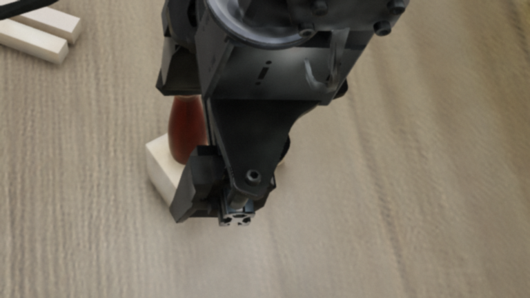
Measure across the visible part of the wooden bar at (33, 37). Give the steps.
Actual size ≈ 1.4 cm
Edges: (28, 53), (37, 29)
Apparent size = √((37 - 28)² + (53 - 29)²) = 26 px
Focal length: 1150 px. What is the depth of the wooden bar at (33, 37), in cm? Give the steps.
Distance = focal length · actual size / apparent size = 1150 · 1.4 / 26 = 61.9 cm
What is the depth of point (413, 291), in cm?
54.8
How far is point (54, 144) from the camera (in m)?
0.583
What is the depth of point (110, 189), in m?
0.570
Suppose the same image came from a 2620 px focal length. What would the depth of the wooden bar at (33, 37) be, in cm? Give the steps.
Distance = focal length · actual size / apparent size = 2620 · 1.4 / 26 = 141.1 cm
